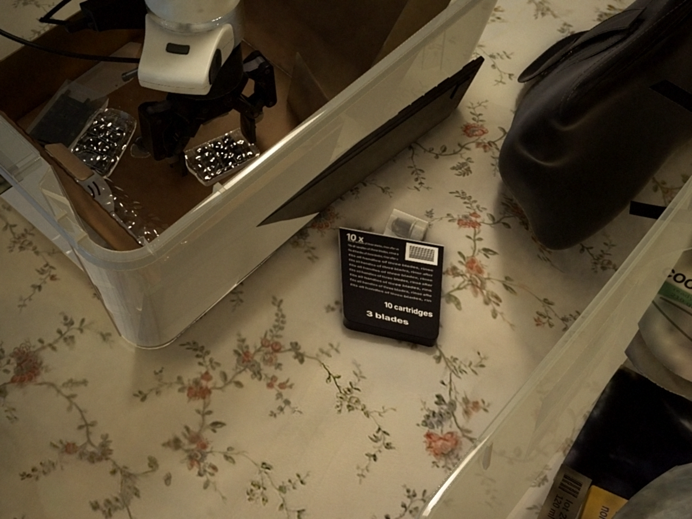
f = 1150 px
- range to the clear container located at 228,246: 1.044 meters
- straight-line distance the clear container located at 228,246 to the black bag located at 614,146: 0.372 meters
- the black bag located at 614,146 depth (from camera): 1.077 meters
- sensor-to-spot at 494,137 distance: 1.274 meters
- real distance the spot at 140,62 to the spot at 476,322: 0.415 meters
